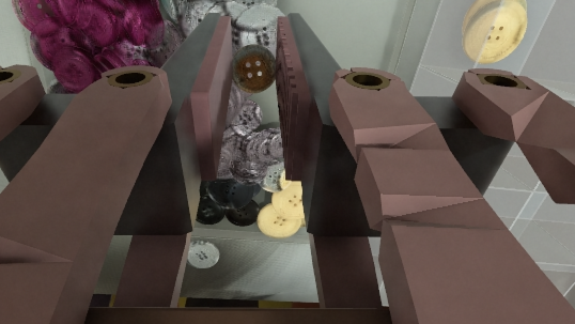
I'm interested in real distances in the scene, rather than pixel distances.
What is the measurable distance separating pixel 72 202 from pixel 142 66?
0.096 feet

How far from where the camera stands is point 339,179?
0.050 metres

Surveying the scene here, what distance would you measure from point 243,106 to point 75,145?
0.153 m

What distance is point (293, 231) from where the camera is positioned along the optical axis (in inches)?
8.70

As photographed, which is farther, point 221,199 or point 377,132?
point 221,199

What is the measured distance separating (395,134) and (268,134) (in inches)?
5.74

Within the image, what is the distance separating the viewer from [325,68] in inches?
2.49

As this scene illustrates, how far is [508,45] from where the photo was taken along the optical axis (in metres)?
0.177

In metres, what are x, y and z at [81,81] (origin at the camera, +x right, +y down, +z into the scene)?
(-0.102, -0.040, 0.152)

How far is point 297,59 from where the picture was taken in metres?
0.069

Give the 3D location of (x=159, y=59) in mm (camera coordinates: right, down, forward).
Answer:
(-64, -51, 158)

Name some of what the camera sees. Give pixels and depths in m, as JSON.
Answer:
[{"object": "small brown button", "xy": [267, 73], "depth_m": 0.110}, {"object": "large gray button", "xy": [202, 259], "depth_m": 0.234}]

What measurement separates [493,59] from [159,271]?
193 millimetres

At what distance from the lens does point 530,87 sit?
47 mm

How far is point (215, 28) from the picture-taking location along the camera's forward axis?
87 mm

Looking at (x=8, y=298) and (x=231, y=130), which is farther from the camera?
(x=231, y=130)

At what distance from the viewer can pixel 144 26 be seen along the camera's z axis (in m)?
0.149

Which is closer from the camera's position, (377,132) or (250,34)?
(377,132)
